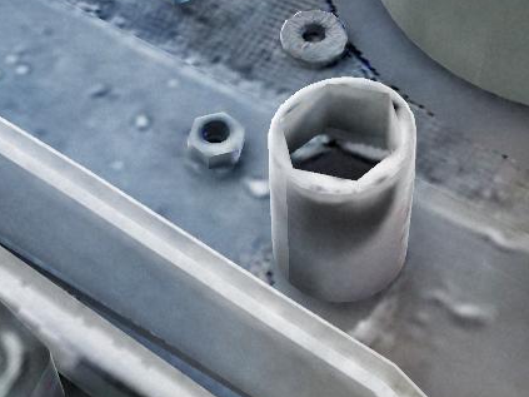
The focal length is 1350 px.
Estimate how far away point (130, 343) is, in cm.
35.2
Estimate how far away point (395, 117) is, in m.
0.329
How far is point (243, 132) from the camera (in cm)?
38.8
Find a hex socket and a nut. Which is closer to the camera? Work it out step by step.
Hex socket: at (335, 251), depth ~ 33.9 cm
Nut: at (236, 139), depth ~ 38.5 cm
Depths: 33.9 < 38.5
Closer to the camera: hex socket
